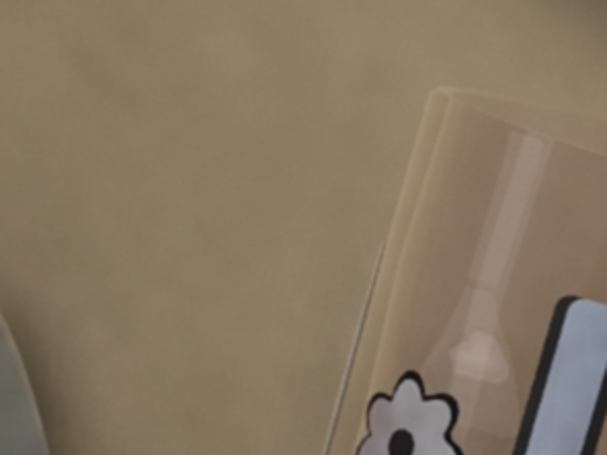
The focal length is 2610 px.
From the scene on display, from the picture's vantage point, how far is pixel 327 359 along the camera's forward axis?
0.412 metres

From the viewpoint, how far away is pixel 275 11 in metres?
0.414

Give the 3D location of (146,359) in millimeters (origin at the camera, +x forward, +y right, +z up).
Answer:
(414, -25, -21)

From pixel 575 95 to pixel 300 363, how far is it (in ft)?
0.199

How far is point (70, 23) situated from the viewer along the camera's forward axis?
416 millimetres

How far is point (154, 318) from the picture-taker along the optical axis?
1.357 feet

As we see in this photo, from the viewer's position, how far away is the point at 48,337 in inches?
16.32

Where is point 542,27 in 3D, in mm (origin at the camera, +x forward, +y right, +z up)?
(412, 38, 32)

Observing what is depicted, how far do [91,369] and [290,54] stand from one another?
59 mm

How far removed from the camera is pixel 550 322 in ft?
1.123

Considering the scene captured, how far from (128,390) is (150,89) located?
48mm

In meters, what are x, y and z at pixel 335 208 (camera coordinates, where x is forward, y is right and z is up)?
(0.413, 0.005, 0.003)

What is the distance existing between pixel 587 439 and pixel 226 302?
0.089m

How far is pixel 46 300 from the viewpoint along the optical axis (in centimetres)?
41.5

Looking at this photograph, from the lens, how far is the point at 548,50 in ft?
1.350

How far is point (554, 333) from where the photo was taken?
13.47 inches
